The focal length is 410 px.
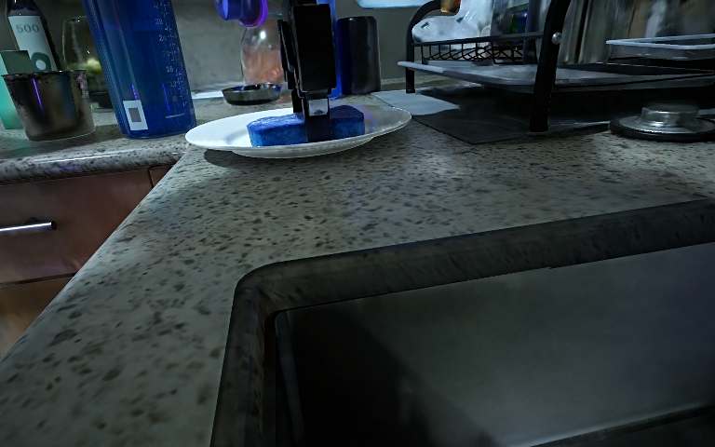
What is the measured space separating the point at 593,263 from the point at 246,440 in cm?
18.7

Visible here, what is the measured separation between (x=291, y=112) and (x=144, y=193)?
0.209m

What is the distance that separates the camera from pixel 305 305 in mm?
188

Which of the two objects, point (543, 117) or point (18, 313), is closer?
point (543, 117)

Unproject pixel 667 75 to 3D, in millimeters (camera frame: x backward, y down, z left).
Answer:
(-397, -143, -301)

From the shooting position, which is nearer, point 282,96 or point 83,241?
point 83,241

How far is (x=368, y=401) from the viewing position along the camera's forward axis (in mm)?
217

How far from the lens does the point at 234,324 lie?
14.6cm

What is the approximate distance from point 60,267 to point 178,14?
2.262 ft

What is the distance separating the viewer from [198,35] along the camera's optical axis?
973 mm

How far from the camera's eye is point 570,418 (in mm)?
256

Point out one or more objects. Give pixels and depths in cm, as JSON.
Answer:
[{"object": "blue water bottle", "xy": [121, 33], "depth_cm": 44.3}, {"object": "small metal cup", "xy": [41, 115], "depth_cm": 51.6}, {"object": "black dish rack", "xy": [519, 74], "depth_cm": 56.8}]

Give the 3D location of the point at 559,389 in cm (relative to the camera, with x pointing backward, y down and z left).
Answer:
(-24.4, 9.9, -12.1)

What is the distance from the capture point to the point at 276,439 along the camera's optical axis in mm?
128

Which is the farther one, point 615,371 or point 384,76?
point 384,76

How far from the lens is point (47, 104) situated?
0.513m

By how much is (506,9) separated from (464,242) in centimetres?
44.6

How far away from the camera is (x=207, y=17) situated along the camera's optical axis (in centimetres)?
96.2
